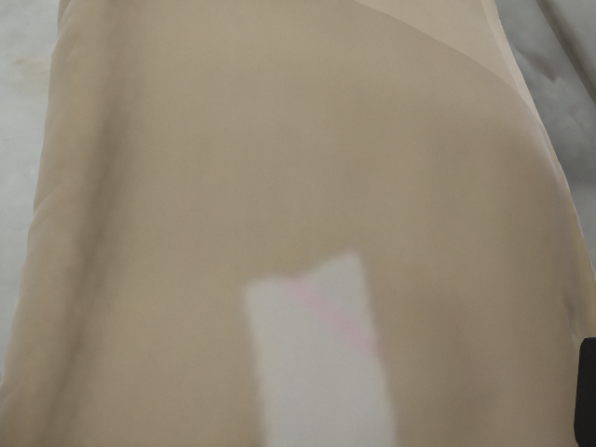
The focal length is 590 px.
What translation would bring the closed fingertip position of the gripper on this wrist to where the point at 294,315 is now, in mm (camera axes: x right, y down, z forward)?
(6, -10, 5)

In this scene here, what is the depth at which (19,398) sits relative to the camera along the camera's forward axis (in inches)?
3.13

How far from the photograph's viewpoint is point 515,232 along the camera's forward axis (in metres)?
0.106

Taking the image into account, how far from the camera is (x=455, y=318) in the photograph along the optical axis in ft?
0.304

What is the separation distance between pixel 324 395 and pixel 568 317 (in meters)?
0.057

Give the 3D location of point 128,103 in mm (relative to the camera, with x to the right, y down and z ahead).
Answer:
(-28, -20, 96)

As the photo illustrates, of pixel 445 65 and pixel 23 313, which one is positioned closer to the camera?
pixel 23 313

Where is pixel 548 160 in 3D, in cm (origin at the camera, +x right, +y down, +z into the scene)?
(5.5, -1.4, 12.8)

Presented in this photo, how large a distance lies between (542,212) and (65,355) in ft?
0.290

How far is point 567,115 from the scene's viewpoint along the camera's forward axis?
0.730 feet

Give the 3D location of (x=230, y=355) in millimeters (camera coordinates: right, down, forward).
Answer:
(-9, 18, 81)

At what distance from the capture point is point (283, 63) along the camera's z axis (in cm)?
9.8

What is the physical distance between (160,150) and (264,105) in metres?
0.018

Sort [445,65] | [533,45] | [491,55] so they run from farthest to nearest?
1. [533,45]
2. [491,55]
3. [445,65]

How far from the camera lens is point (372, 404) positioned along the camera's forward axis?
0.083m

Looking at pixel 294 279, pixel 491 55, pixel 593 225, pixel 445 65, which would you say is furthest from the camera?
pixel 593 225

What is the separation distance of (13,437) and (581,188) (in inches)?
7.51

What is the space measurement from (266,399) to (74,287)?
0.105 ft

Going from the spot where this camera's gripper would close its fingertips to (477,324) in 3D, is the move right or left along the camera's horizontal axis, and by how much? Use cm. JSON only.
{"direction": "right", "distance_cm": 3.5}

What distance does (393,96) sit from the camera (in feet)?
0.339

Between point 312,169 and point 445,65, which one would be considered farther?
point 445,65

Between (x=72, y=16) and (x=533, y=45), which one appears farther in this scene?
(x=533, y=45)

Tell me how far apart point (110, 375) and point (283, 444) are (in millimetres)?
26

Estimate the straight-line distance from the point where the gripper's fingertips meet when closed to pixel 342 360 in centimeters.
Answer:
1.4

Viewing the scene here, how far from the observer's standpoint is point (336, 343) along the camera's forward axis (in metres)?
0.084

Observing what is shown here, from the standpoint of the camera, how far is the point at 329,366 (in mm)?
83
